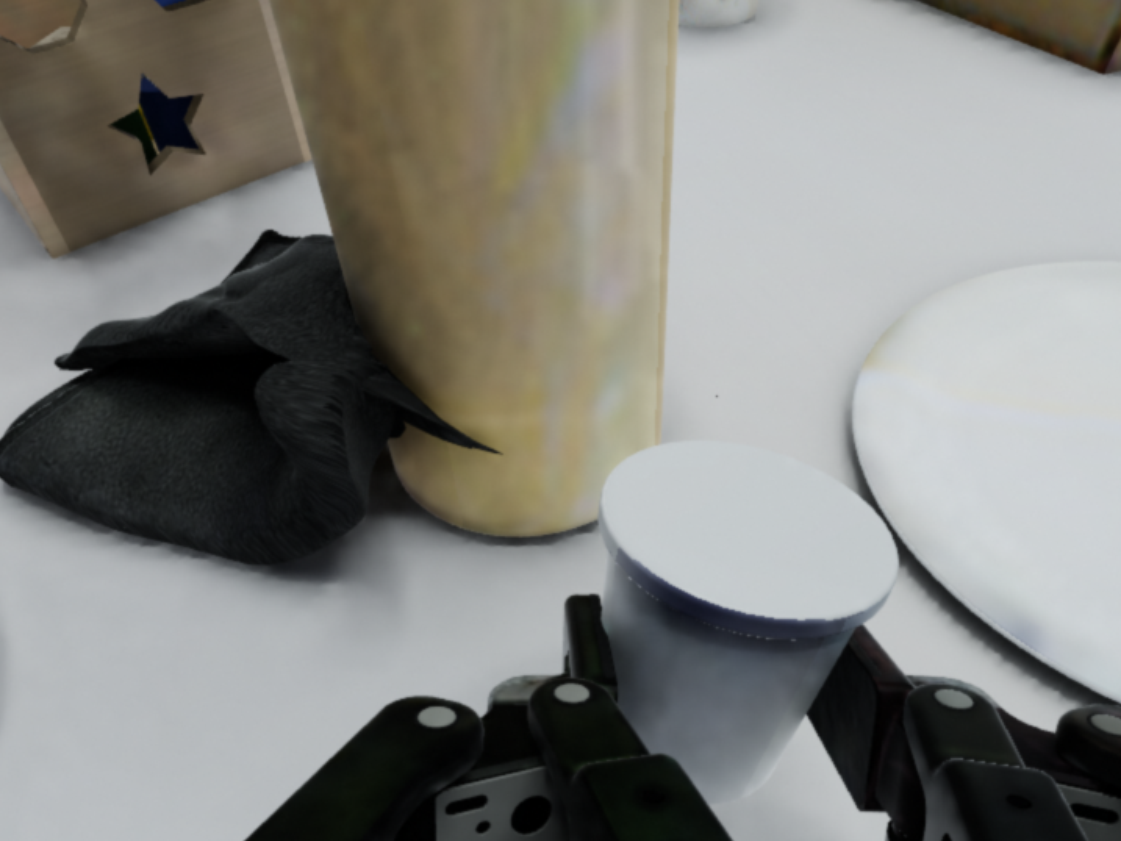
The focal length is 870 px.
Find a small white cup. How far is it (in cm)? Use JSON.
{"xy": [709, 616], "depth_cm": 12.0}
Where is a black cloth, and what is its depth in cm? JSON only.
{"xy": [249, 446], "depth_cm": 26.2}
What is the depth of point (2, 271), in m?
0.398
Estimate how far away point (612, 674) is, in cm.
13.1
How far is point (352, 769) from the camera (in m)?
0.101
